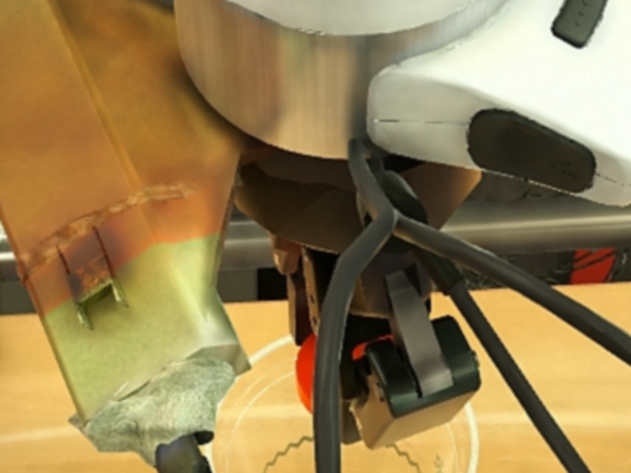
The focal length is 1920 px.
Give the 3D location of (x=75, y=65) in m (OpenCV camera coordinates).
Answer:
(-0.059, -0.042, 0.475)

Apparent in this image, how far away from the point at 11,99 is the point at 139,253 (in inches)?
2.37

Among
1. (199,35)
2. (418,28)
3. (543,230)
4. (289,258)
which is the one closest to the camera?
(418,28)

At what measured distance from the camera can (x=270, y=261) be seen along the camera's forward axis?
0.875m

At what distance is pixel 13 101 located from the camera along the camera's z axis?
479 millimetres

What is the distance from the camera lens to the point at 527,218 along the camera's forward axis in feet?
2.866

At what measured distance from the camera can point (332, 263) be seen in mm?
543

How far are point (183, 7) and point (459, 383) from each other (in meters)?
0.135

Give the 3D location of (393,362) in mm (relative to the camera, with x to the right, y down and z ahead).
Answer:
(21, 34, 520)

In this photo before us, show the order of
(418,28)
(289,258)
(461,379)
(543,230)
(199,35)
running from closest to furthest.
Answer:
1. (418,28)
2. (199,35)
3. (461,379)
4. (289,258)
5. (543,230)

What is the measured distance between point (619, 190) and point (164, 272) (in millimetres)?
107

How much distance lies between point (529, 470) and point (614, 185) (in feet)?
1.152

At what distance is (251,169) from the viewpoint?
0.491 meters

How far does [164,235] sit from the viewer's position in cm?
45.0

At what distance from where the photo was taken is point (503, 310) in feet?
2.693

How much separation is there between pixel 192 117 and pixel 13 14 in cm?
5.7

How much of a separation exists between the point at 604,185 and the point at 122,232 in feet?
0.372

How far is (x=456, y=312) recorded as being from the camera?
2.692 ft

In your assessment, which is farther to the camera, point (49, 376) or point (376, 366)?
point (49, 376)

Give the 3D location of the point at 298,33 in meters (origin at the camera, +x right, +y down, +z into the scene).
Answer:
(-0.004, -0.045, 0.422)

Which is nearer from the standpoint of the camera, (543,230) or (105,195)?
(105,195)

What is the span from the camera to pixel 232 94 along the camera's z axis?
0.455 m

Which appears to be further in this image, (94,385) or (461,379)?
(461,379)
